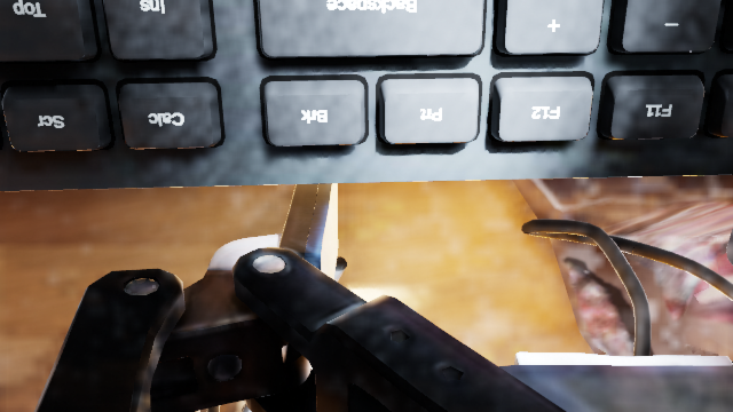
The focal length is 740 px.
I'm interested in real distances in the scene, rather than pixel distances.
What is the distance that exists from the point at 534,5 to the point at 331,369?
0.211 feet

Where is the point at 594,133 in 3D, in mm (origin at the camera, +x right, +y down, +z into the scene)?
(40, -13, 129)

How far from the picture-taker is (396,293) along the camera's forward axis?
0.188 meters

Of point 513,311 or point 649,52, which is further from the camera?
point 513,311

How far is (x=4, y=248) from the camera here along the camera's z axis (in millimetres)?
168

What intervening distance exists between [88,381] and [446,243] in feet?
0.352

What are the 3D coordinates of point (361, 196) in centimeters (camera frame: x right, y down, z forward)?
(-0.1, -0.2, 17.3)

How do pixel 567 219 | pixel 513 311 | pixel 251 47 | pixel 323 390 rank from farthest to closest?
1. pixel 513 311
2. pixel 567 219
3. pixel 251 47
4. pixel 323 390

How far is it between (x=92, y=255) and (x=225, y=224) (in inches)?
1.25

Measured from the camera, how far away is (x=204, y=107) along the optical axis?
119 mm

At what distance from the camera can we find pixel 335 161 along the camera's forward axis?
0.128 metres

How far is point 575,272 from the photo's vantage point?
0.187m

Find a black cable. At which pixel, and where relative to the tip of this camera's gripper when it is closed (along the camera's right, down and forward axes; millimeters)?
(627,275), offset (20, 20, -10)

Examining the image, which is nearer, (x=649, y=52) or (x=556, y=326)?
(x=649, y=52)

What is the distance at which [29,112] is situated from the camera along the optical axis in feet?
0.387

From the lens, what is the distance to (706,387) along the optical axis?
0.306ft

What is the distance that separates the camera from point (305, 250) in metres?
0.122

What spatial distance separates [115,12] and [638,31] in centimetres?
8.2
